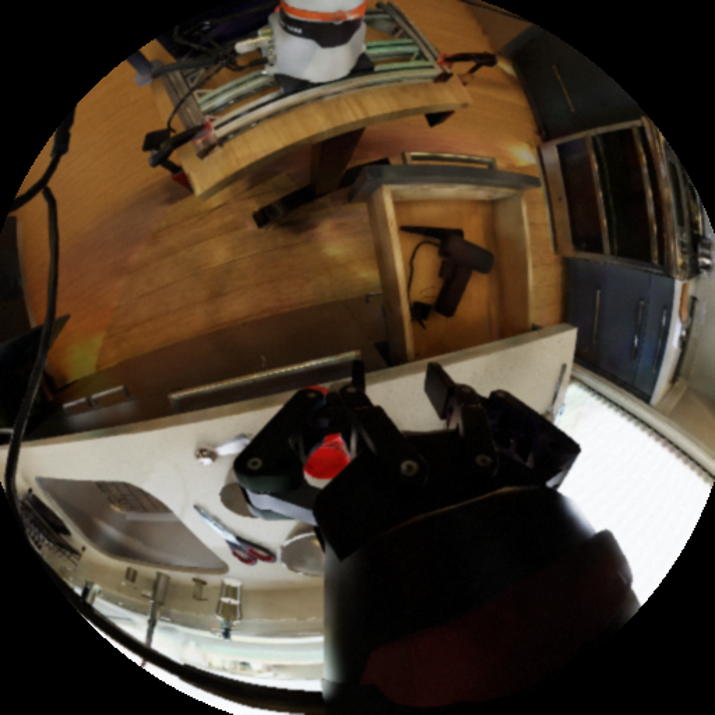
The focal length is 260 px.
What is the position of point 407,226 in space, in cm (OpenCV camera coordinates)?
(8.2, -21.7, 39.1)

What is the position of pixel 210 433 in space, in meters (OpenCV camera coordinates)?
(-0.204, 0.105, 0.310)

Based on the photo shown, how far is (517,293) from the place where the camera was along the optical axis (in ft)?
1.394

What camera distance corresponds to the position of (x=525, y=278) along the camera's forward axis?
390mm

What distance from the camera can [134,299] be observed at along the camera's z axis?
97.5cm

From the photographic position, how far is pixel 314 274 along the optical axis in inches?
44.23

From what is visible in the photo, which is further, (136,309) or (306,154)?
(136,309)

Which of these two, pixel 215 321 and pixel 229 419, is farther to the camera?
pixel 215 321

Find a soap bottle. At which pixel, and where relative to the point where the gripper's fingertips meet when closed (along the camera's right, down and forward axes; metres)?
(228, 585), offset (-0.375, 0.609, 0.278)

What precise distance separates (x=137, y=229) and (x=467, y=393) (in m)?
1.514

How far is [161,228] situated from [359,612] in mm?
1439

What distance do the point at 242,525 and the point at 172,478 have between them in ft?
0.528

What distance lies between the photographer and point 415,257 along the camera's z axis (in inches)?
16.76

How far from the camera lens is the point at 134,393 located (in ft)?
1.639

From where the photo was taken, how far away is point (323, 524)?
0.200ft

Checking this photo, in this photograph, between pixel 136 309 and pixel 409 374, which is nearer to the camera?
pixel 409 374

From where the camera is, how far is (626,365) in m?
0.916

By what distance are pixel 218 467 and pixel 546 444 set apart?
0.403 meters
